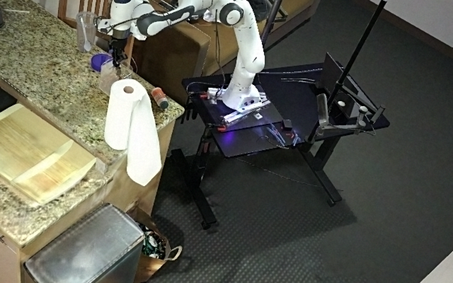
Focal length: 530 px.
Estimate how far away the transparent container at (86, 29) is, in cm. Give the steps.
True size ≈ 19.4 cm
Endpoints: (86, 11), (86, 52)
Size in pixels = 52 − 11 = 41 px
Depth = focal length × true size ÷ size in pixels = 530 × 19.4 ÷ 41 = 250.8 cm
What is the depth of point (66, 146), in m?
2.29
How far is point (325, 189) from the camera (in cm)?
363.0
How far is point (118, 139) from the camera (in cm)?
218.5
